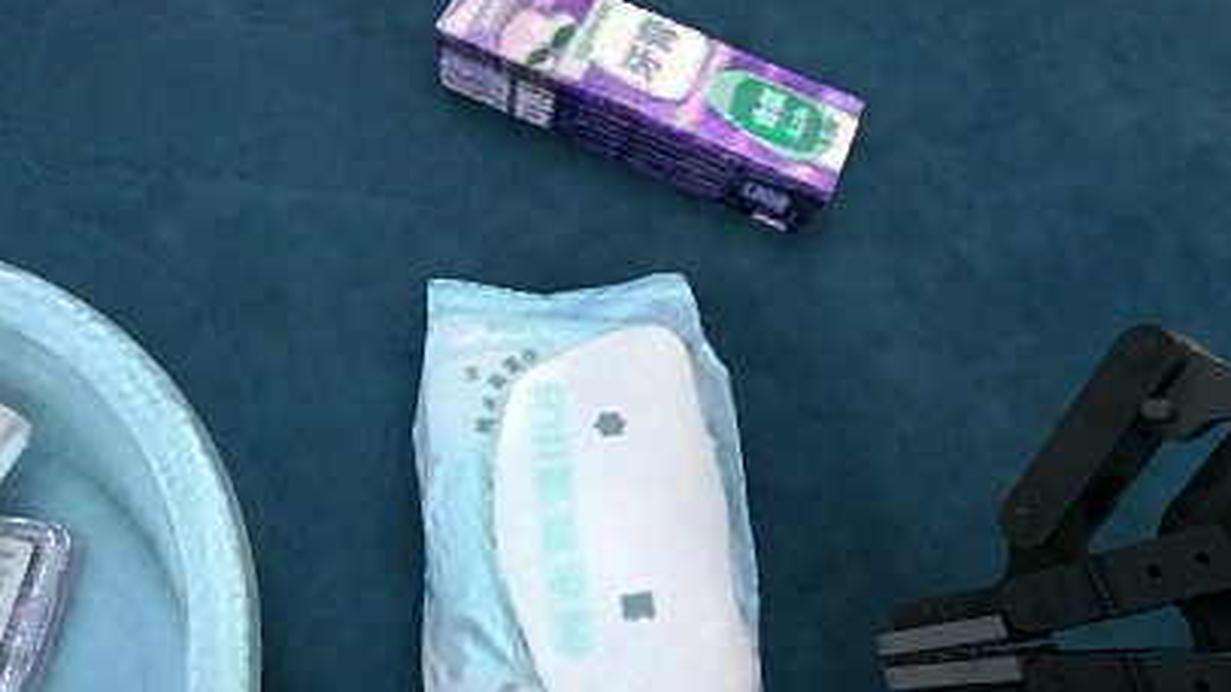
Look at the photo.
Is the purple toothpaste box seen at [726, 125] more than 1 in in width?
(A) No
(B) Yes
(B)
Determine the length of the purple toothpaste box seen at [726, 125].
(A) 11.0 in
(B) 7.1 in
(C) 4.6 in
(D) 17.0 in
(B)
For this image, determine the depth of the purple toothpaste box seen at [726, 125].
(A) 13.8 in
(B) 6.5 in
(A)
